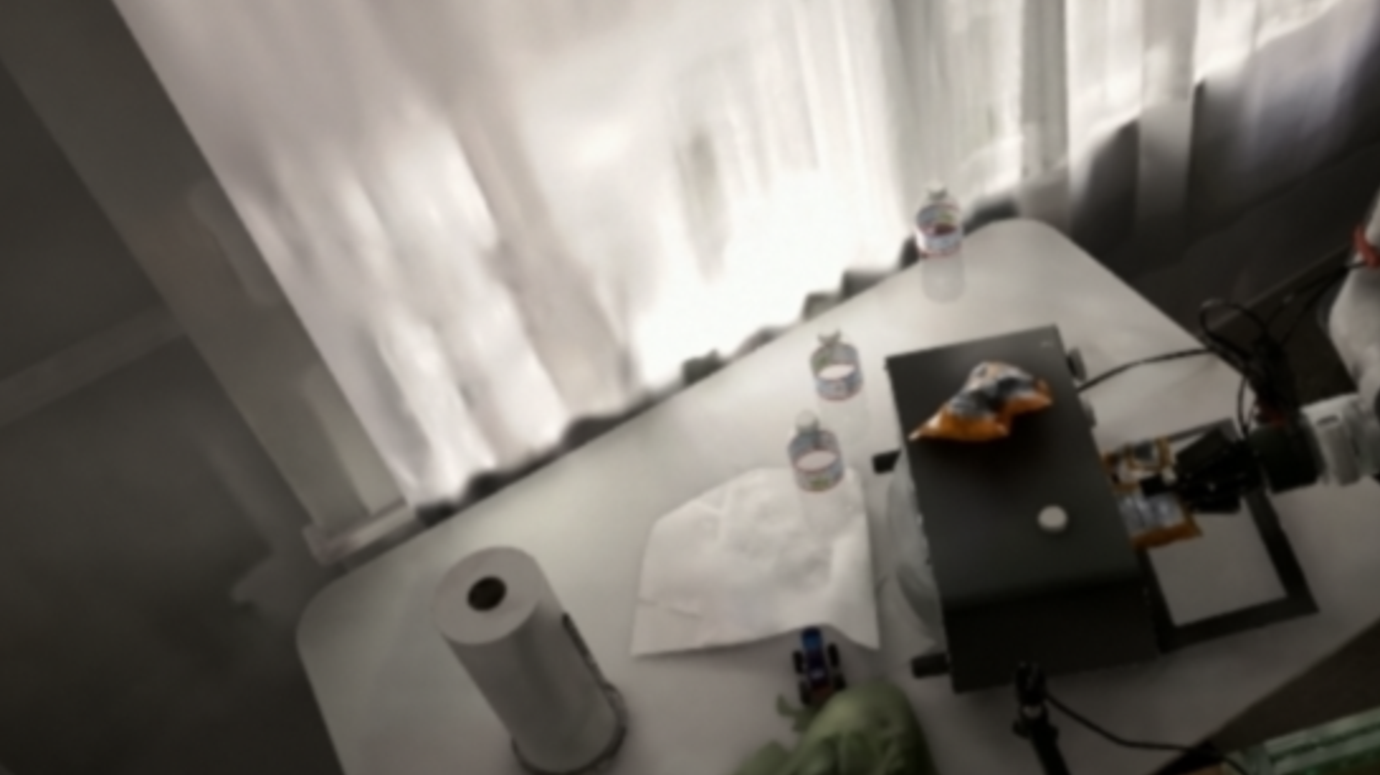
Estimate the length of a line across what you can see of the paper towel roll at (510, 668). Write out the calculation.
Real size ≈ 10.6 cm
Edge pixels: (478, 687), (569, 635)
Size in the image = √((569 − 478)² + (687 − 635)²) = 105 px
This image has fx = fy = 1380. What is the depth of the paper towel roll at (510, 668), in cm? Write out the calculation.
Depth = focal length × real size ÷ size in the image = 1380 × 10.6 ÷ 105 = 139.3 cm
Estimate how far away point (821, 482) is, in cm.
162.8
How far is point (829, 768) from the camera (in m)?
1.422
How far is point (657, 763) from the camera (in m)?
1.549
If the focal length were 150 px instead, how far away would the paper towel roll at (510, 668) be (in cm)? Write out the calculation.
Depth = focal length × real size ÷ size in the image = 150 × 10.6 ÷ 105 = 15.1 cm
